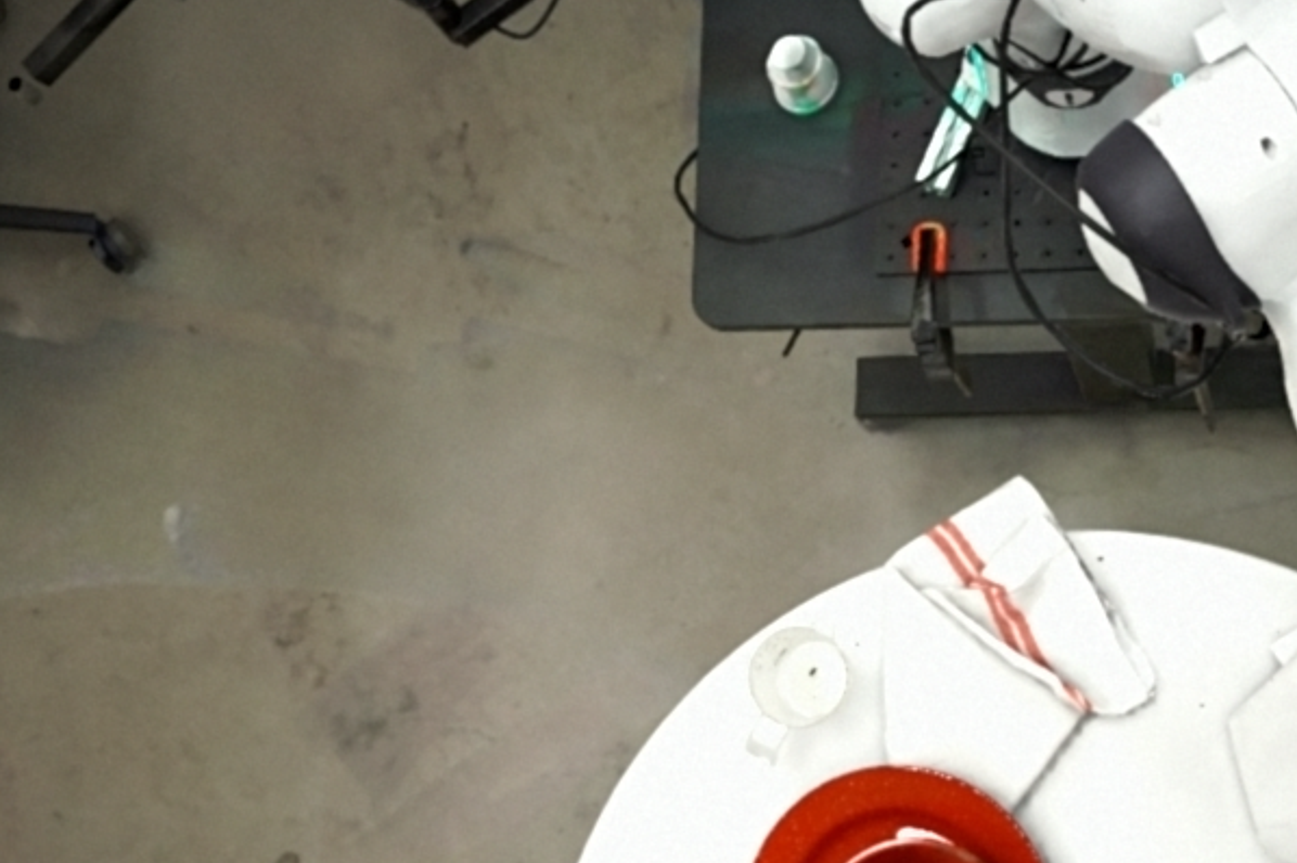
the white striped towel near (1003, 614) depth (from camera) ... 1.65 m.
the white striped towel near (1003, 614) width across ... 0.21 m.
